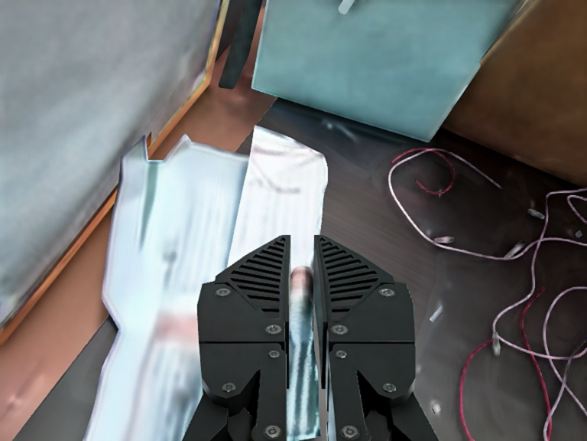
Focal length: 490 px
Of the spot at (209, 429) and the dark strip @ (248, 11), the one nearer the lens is the spot at (209, 429).
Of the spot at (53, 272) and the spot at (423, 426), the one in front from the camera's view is the spot at (423, 426).
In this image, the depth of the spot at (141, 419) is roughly 8.7 in.
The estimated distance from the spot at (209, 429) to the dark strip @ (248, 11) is 11.3 in.
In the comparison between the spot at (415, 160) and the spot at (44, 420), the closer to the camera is the spot at (44, 420).
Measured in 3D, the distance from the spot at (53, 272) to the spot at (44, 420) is 3.4 in.
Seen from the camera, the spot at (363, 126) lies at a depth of 14.7 in.
